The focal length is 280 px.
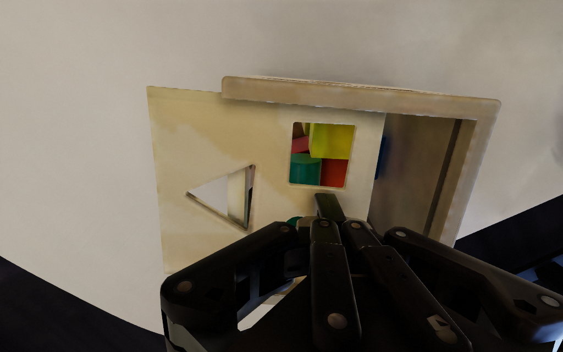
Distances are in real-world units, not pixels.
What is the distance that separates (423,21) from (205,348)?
295 mm

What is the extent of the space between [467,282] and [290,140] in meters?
0.102

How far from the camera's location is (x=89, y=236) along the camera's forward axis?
0.338m

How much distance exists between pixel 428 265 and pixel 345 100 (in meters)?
0.083

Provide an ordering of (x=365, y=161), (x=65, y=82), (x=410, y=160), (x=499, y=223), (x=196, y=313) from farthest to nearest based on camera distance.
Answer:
(x=499, y=223) > (x=65, y=82) > (x=410, y=160) > (x=365, y=161) > (x=196, y=313)

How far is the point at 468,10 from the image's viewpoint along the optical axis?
0.806ft

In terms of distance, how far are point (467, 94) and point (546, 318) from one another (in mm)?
251

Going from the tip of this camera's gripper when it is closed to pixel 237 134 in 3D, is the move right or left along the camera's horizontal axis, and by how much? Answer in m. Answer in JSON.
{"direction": "left", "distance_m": 0.050}

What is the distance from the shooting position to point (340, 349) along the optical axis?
0.063 meters

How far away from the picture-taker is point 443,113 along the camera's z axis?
0.137 meters

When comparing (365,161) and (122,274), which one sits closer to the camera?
(365,161)

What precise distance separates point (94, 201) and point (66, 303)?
57.82 inches

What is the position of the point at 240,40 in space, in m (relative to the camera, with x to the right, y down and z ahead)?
(-0.038, -0.126, 0.259)

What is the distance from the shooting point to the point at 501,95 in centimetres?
27.0

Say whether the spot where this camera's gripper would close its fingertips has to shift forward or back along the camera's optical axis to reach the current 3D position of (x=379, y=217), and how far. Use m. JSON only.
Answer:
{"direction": "forward", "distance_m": 0.089}

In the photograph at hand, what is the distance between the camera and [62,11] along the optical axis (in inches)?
10.01

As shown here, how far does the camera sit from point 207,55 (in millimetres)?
264

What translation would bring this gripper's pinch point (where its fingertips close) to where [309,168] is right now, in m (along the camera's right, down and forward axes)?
(-0.005, -0.025, 0.035)

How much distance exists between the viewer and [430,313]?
72 mm

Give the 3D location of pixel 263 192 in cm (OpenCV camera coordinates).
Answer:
(-1.1, 1.0, 16.8)

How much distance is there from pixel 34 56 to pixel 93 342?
171.5 centimetres

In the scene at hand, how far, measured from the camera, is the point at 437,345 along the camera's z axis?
63 millimetres

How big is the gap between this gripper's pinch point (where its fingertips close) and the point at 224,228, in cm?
6.4

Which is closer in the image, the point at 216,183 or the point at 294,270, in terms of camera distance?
the point at 294,270

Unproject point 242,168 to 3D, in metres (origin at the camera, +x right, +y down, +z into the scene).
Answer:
(-0.023, -0.004, 0.163)

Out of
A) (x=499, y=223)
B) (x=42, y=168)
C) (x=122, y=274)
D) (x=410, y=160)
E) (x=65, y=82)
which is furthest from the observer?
(x=499, y=223)

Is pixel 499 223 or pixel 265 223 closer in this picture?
pixel 265 223
